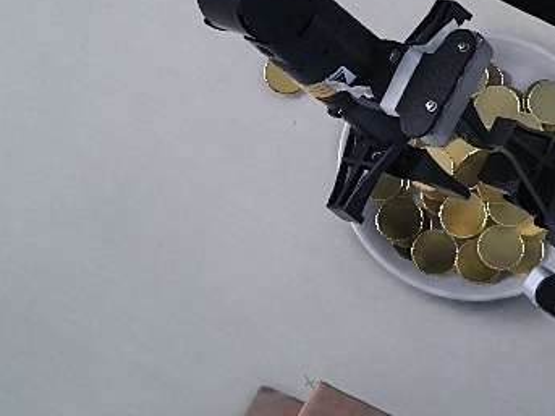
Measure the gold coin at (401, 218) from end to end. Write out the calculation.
Real size: about 3.4 cm
Opposite edges: (377, 218), (423, 218)
Size in the image = 423 - 377 = 46 px
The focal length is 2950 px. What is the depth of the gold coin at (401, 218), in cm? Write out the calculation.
Depth = focal length * real size / size in the image = 2950 * 3.4 / 46 = 218.0 cm
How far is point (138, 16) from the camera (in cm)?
217.3
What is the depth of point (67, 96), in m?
2.156
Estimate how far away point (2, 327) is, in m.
2.105
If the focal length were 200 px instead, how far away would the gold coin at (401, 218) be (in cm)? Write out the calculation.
Depth = focal length * real size / size in the image = 200 * 3.4 / 46 = 14.8 cm
